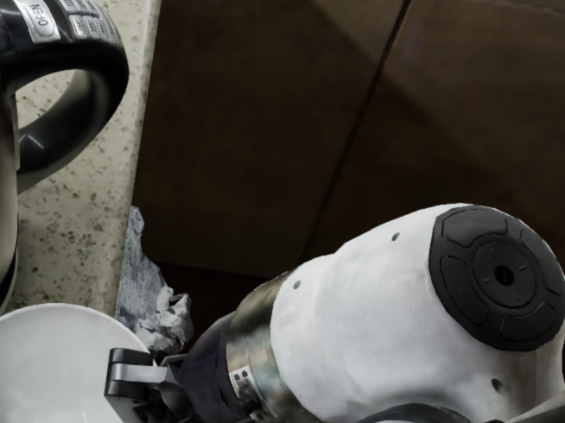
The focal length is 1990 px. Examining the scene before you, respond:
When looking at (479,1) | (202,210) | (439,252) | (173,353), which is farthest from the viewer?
(202,210)

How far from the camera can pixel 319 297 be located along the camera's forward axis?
914mm

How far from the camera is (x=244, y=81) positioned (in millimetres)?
1655

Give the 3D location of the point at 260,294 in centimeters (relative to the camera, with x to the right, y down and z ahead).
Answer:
(-1.1, 4.1, 98.0)

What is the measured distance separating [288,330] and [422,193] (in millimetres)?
898

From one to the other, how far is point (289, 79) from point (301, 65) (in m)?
0.030

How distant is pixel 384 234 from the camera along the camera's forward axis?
0.891m

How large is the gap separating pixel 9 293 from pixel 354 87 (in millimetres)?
506

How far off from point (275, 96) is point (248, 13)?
0.468 ft

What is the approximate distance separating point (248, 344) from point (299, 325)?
0.143ft

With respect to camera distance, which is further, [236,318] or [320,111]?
[320,111]

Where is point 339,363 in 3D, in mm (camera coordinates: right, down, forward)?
(26, 69, 905)

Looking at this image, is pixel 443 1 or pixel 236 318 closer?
pixel 236 318

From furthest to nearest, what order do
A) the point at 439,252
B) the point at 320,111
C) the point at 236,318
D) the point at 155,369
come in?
the point at 320,111 > the point at 155,369 > the point at 236,318 > the point at 439,252

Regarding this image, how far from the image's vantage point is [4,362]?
117.0cm

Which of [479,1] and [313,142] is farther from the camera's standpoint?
[313,142]

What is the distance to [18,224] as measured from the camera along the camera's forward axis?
1.228m

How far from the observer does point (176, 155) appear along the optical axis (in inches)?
71.24

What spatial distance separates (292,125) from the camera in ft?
5.657

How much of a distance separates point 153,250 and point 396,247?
1.177 metres

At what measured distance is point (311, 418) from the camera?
0.955m

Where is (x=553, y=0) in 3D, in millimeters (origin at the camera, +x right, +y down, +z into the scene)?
(200, -156, 1477)

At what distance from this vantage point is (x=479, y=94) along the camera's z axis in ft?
5.343
